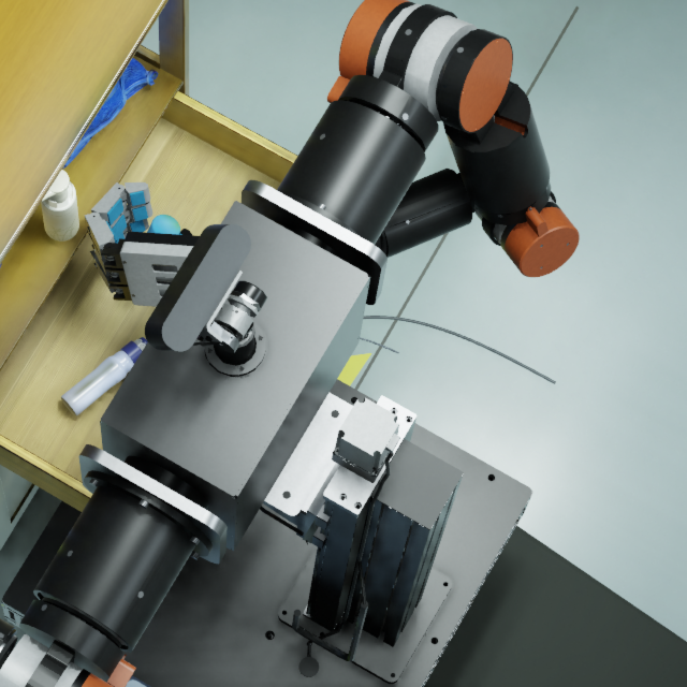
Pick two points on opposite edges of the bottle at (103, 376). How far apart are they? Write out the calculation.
Real span ≈ 10.8 cm
Opposite edges: (66, 407), (129, 356)
Apparent span = √((129 - 66)² + (407 - 356)²) = 81 px
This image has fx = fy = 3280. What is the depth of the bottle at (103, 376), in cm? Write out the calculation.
Distance = focal length × real span / apparent span = 3280 × 10.8 / 81 = 437.3 cm
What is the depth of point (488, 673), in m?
4.89
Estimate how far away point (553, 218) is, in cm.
408.7
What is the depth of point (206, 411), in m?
3.71
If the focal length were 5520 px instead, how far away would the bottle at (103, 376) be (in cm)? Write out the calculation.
Distance = focal length × real span / apparent span = 5520 × 10.8 / 81 = 736.0 cm
